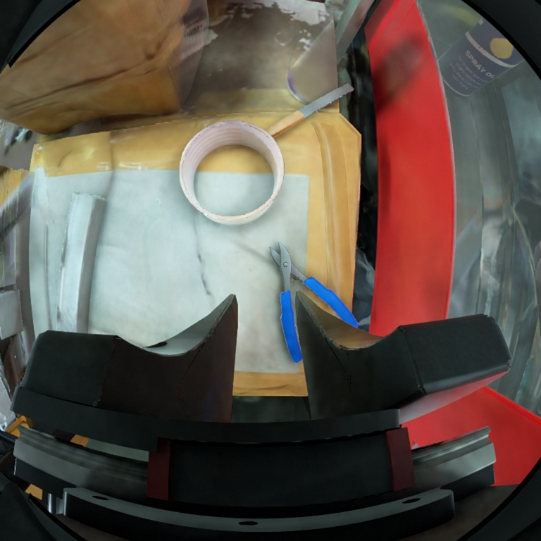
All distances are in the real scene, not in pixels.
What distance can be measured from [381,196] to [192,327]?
25.8 centimetres

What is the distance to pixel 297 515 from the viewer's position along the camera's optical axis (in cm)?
2.4

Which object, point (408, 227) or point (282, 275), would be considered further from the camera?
point (282, 275)

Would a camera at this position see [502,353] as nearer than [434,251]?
Yes

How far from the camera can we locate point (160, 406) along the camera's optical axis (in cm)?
4.7

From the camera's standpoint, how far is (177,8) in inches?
5.14

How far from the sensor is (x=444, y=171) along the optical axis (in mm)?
169

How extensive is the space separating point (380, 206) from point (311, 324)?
22.8 centimetres

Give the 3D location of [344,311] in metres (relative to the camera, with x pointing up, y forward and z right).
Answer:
(-0.042, 0.267, 0.076)

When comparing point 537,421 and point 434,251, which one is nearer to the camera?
point 537,421

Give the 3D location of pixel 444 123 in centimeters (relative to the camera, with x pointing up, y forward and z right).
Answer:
(11.4, 15.9, 13.6)

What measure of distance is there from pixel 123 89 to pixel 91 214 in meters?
0.12

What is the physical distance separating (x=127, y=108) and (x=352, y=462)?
1.019 ft

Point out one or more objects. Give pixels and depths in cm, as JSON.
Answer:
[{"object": "blue handled pliers", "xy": [339, 306], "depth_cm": 26.6}, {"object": "tape roll", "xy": [225, 132], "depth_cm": 22.0}, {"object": "silver file", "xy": [284, 124], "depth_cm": 24.2}, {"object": "light grey block", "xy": [72, 303], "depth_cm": 22.6}]

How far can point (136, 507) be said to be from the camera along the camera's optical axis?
0.073 ft

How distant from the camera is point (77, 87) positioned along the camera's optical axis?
146mm

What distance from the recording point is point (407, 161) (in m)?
0.22

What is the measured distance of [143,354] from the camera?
4.3 cm
